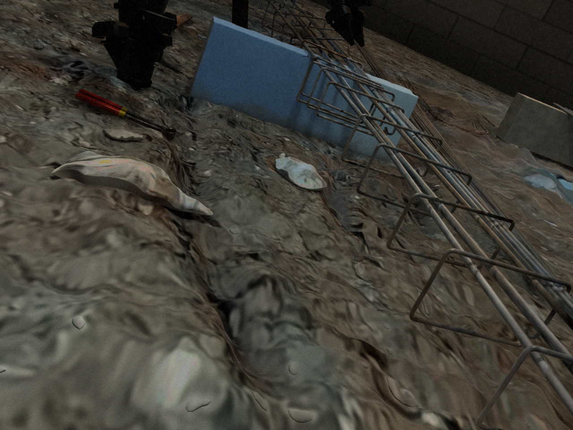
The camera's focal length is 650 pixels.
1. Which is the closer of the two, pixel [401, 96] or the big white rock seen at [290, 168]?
the big white rock seen at [290, 168]
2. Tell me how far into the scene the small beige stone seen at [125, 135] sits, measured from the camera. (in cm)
124 cm
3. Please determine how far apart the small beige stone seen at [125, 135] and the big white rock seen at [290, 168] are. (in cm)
37 cm
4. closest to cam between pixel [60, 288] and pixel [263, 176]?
pixel [60, 288]
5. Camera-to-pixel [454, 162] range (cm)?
210 cm
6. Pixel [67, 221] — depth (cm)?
91 cm
